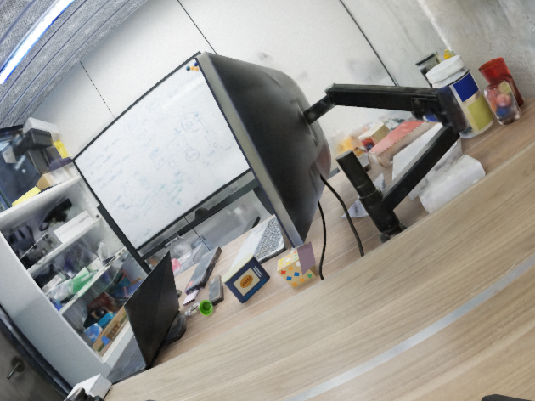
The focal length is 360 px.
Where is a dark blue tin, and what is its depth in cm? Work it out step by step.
Pixel: (239, 280)
Edges: (234, 265), (257, 290)
Apparent size = √((257 - 234)² + (290 - 265)²) = 34 px
Physical size ≈ 8.7 cm
Distance from the camera = focal length · physical size / apparent size = 360 · 8.7 / 34 = 92.1 cm
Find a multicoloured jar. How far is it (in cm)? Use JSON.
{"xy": [506, 104], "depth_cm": 77.3}
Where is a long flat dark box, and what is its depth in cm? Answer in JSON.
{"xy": [196, 279], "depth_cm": 118.8}
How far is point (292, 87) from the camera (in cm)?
90.5
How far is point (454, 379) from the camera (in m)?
0.30
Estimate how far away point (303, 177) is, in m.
0.72
